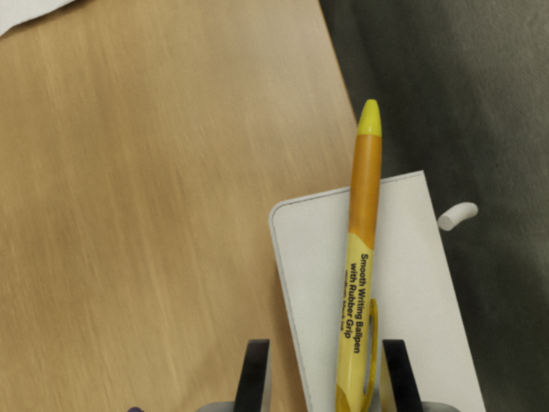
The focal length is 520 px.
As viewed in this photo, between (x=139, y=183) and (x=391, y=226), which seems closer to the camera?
(x=391, y=226)

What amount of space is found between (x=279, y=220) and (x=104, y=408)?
161 millimetres

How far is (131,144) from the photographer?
1.023 feet

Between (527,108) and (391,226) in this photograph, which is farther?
(527,108)

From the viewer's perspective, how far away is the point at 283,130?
30.7cm

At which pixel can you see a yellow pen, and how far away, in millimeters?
(354, 309), 201 millimeters

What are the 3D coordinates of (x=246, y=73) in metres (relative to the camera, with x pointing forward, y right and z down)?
(0.312, -0.017, -0.081)

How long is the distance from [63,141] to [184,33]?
0.097 metres

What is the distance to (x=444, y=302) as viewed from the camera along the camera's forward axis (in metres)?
0.211

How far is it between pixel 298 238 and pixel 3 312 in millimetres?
190

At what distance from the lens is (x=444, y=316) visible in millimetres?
210

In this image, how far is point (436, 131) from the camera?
1.373 feet

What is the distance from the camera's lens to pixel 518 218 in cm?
32.2

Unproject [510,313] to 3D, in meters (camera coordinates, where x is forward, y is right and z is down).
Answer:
(0.375, 0.175, 0.080)

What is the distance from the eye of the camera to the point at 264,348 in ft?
0.532

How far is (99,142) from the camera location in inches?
12.32

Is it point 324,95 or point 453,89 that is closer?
point 324,95

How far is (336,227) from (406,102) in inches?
11.53
